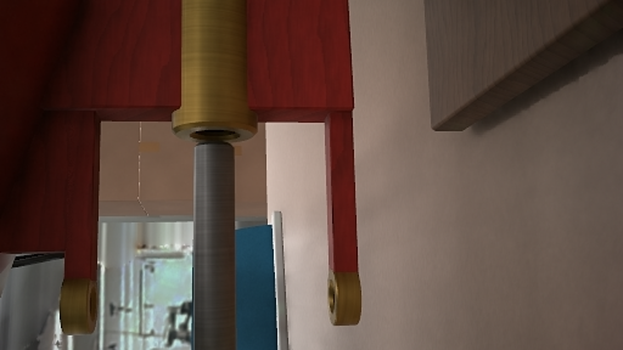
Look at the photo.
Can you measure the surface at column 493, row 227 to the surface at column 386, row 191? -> 0.157 metres
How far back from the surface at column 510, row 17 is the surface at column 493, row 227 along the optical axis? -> 0.053 metres
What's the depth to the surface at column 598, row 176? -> 0.177 metres
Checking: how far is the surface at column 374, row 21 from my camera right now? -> 0.429 metres
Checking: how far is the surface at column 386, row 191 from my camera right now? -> 0.400 metres
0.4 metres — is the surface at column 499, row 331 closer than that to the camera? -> yes
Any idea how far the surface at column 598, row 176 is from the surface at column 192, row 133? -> 0.105 metres
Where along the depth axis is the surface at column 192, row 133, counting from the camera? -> 0.167 metres
